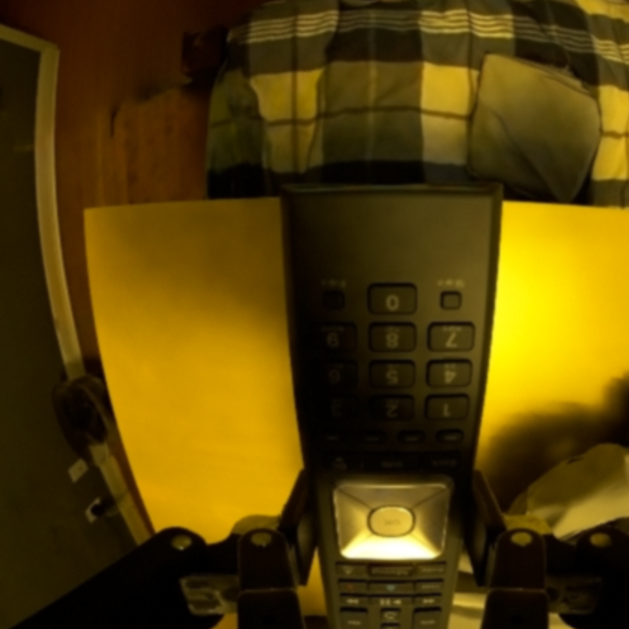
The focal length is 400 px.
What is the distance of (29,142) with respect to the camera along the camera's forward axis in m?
1.271

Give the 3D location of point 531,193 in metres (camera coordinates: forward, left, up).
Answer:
(0.517, -0.324, 0.181)

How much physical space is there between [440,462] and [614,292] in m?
0.164

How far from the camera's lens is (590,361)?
0.191m

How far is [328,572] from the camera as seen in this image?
0.119 metres

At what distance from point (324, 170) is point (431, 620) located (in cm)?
56.0

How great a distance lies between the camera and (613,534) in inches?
2.56

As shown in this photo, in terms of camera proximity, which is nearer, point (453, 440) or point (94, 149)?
point (453, 440)

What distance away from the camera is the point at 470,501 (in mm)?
104

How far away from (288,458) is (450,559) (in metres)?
0.146

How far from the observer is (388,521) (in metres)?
0.107

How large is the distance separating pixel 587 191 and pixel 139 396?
2.188 feet

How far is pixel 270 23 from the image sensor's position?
513 millimetres

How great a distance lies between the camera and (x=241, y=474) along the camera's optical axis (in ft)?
0.833

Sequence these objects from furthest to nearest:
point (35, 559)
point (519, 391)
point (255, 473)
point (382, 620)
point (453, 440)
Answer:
point (35, 559) → point (255, 473) → point (519, 391) → point (382, 620) → point (453, 440)

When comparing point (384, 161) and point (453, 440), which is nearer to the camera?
point (453, 440)

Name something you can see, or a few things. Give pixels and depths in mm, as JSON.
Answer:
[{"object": "folded grey cloth", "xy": [509, 136], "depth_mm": 495}, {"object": "black remote control", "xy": [363, 310], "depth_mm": 89}]

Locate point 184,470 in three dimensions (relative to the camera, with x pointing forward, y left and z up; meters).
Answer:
(0.263, 0.096, -0.111)
